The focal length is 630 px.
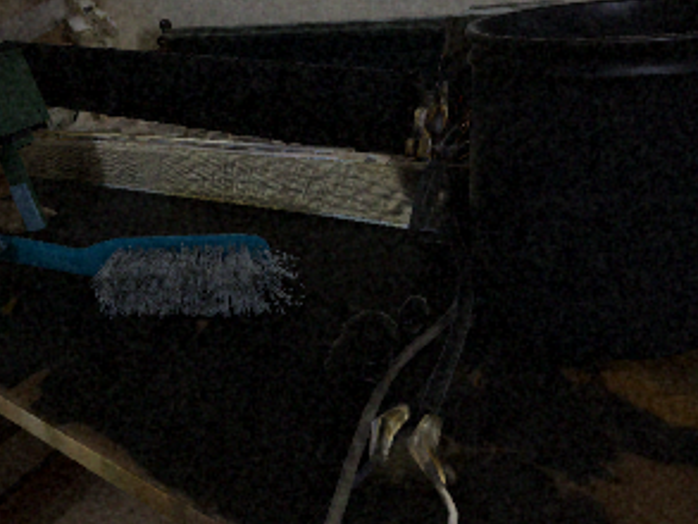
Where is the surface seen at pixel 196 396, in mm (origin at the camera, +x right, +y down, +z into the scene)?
(-100, 84, 392)

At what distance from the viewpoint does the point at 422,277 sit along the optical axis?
1.709 ft

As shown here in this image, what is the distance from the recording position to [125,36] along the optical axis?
1254 millimetres

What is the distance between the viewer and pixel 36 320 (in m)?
0.479

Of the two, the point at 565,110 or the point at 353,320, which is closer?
the point at 565,110

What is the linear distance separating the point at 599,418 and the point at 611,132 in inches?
5.94

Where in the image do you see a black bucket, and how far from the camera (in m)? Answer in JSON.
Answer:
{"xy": [670, 115], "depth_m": 0.340}

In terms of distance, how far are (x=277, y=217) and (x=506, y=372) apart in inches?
12.15

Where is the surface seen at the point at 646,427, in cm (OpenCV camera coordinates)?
(14.6, 8.4, 36.9)

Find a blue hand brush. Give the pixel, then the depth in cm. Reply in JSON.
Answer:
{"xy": [184, 263], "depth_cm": 47.2}

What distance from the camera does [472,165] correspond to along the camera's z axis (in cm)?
43.2

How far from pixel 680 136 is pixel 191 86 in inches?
20.73

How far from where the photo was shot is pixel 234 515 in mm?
312

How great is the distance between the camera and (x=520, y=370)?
41.3cm

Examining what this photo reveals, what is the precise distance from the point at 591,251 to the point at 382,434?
15.7cm

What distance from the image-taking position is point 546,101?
1.171ft

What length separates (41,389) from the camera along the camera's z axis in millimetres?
399
